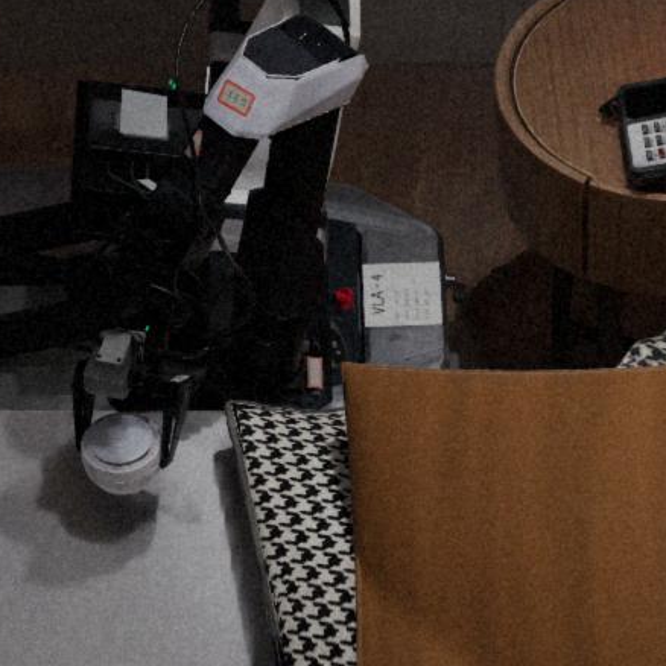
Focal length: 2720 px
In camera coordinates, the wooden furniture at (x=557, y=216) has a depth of 3.0 metres.
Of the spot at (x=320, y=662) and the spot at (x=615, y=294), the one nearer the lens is the spot at (x=320, y=662).
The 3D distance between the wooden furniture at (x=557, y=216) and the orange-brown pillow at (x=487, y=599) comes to 0.7 metres.
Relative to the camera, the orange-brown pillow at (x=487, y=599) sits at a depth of 2.4 metres.
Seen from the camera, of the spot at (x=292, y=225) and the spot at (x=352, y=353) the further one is the spot at (x=352, y=353).
